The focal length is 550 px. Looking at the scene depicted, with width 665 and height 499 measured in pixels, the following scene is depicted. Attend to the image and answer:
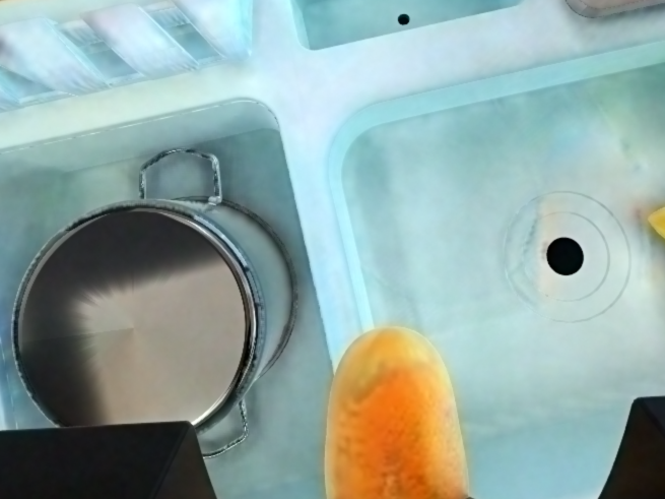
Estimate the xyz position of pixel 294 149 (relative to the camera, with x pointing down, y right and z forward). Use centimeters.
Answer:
(-3.9, -1.4, 21.0)

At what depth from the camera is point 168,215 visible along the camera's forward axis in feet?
0.66

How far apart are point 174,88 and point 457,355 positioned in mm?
174

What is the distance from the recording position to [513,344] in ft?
0.87

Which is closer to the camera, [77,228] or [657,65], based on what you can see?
[77,228]

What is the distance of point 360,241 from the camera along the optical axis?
266 mm

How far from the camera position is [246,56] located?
0.679 feet

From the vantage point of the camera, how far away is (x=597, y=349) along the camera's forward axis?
262 mm

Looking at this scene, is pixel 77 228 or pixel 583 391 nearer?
pixel 77 228

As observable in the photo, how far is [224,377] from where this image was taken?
0.20 metres

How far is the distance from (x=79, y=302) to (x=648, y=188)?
0.25 meters

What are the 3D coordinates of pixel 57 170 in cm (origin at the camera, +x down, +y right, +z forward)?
(-3.8, -12.3, 26.2)

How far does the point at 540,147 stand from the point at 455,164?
0.04 meters

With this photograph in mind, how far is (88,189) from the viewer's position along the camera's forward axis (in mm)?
273

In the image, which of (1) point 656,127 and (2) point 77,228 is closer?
(2) point 77,228

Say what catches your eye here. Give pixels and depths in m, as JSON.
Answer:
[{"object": "orange brown hot dog bun", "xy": [378, 375], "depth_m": 0.136}, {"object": "silver metal pot", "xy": [80, 336], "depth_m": 0.208}]

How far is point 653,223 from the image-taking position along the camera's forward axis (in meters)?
0.24

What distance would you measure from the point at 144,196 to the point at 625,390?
24.4 cm
